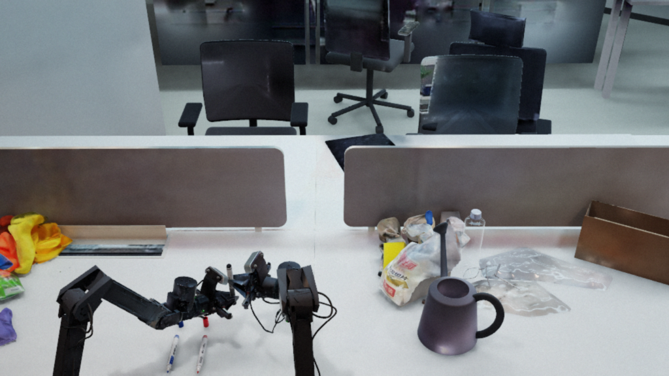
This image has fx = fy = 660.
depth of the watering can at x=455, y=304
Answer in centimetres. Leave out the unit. 178
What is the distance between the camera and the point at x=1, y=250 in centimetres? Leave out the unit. 214
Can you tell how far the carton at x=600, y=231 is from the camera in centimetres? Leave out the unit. 214
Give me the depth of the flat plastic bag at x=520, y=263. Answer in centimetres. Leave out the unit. 219
